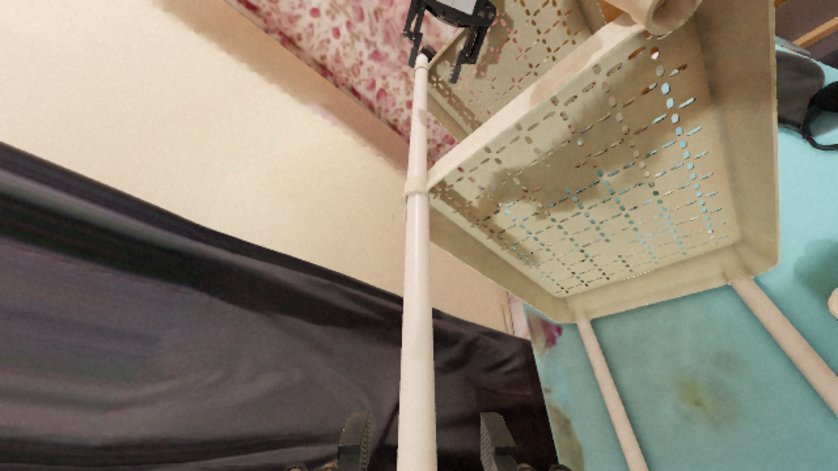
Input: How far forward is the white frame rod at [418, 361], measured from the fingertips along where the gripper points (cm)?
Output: 4.4cm
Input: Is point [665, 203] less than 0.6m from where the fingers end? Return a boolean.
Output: true
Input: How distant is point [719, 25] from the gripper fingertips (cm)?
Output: 28.1cm
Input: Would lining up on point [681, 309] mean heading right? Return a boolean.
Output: true
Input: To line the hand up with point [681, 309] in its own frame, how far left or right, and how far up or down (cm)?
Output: 35.9cm right; 1.9cm down
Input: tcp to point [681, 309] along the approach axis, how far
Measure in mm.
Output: 267mm
